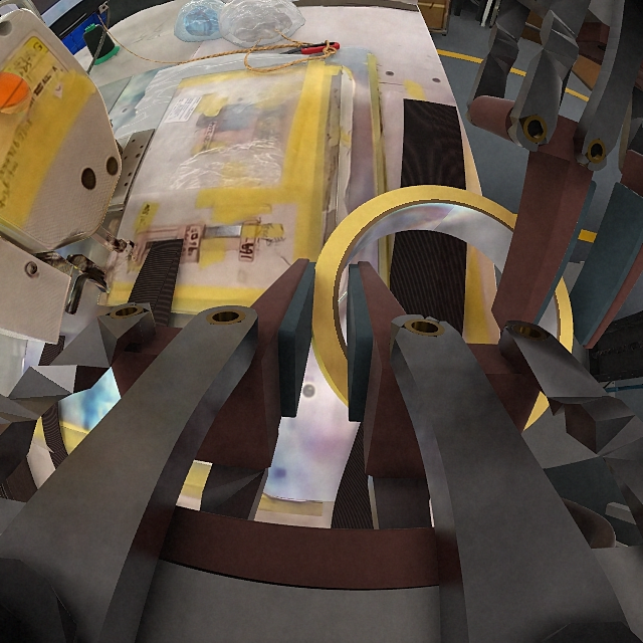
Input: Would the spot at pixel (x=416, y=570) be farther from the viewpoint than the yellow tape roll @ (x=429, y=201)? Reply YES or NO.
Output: NO
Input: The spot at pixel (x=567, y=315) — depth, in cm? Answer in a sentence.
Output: The spot at pixel (x=567, y=315) is at a depth of 9.3 cm.
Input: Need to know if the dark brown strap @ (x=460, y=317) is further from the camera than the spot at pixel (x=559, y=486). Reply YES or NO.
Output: NO
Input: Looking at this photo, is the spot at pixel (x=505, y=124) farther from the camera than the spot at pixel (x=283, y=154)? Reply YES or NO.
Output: NO
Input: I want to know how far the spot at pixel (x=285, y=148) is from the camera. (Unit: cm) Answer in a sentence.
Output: Seen from the camera, the spot at pixel (x=285, y=148) lies at a depth of 30.4 cm.
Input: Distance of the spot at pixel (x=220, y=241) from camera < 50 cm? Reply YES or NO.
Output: YES
